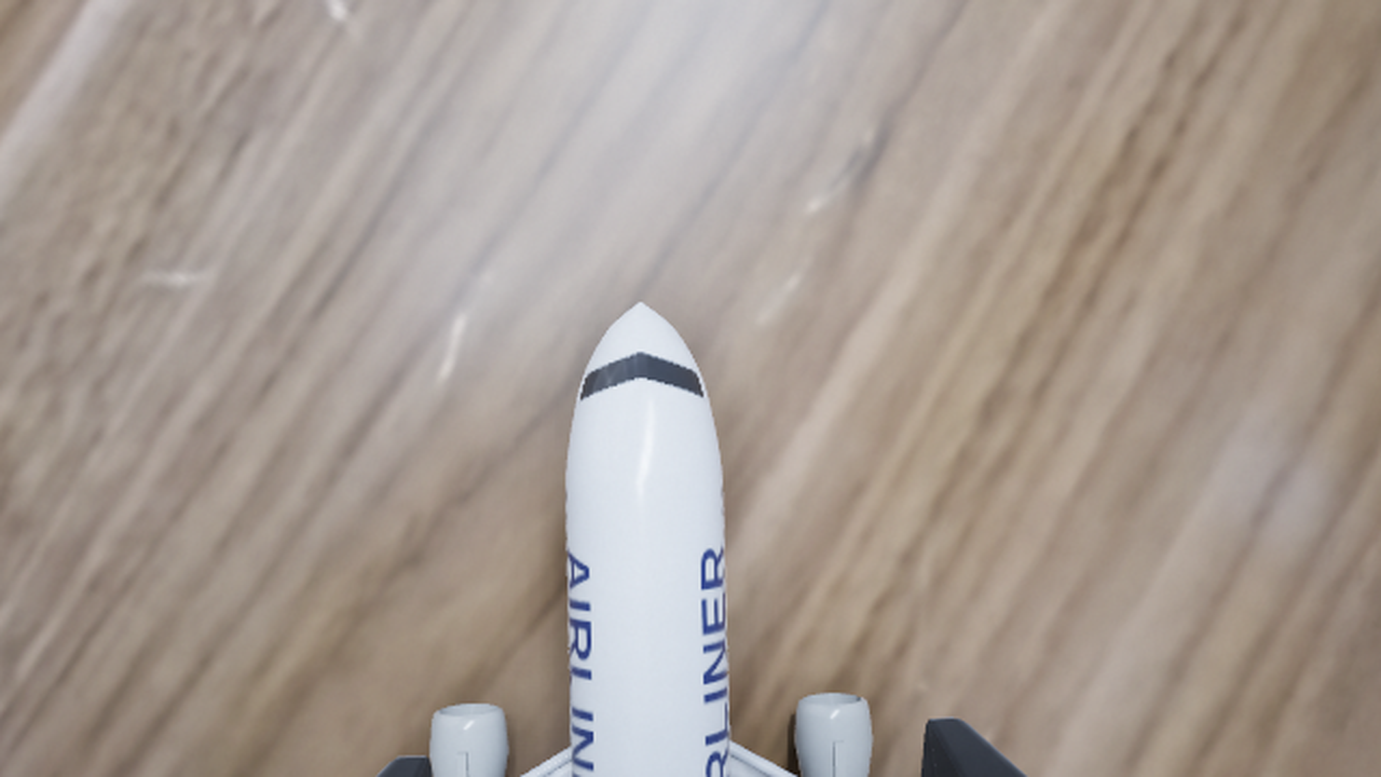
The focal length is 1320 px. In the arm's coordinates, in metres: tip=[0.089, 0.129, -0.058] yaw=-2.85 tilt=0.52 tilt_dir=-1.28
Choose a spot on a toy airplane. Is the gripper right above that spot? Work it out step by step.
Toy airplane: pixel (663, 663)
Going straight down, the gripper lands at: (676, 722)
Gap right in the picture ≈ -0.001 m
Gap up in the picture ≈ 0.007 m
Picture right, in the arm's axes = (cos(yaw), sin(yaw)) = (cos(-2.85), sin(-2.85)) = (-0.958, -0.287)
Picture up, in the arm's axes = (-sin(yaw), cos(yaw)) = (0.287, -0.958)
Move = gap right × picture right + gap up × picture up = -0.001 × (-0.958, -0.287) + 0.007 × (0.287, -0.958) = (0.003, -0.006) m
Goal = tip + move = (0.089, 0.129) + (0.003, -0.006) = (0.092, 0.123) m
Length of the move = √(0.003² + (-0.006)²) = 0.007 m
Lined up (within 0.02 m)? 0.007 < 0.02, so yes
